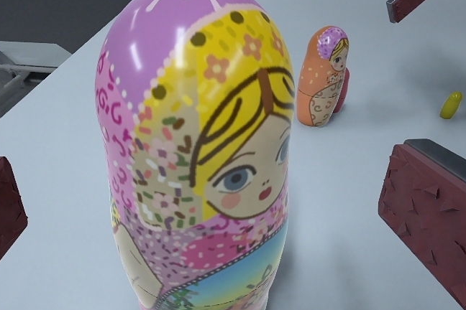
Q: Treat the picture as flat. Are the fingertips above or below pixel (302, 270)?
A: Above
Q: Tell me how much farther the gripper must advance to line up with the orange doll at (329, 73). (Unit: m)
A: Around 0.258m
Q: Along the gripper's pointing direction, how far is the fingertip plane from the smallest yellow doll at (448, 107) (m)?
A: Around 0.283m
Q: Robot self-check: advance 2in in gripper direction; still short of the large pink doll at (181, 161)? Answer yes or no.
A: No
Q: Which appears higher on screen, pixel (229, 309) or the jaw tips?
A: The jaw tips
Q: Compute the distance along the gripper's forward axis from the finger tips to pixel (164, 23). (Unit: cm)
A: Around 3.0cm
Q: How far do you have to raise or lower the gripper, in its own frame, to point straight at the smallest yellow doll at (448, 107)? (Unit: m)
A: 0.057m down
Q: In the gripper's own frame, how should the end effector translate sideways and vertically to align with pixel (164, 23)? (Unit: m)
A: 0.009m left, then 0.030m up
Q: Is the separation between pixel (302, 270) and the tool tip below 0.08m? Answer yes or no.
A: No
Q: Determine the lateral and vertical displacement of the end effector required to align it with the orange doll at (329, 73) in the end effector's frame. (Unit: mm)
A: 116mm right, then 19mm down
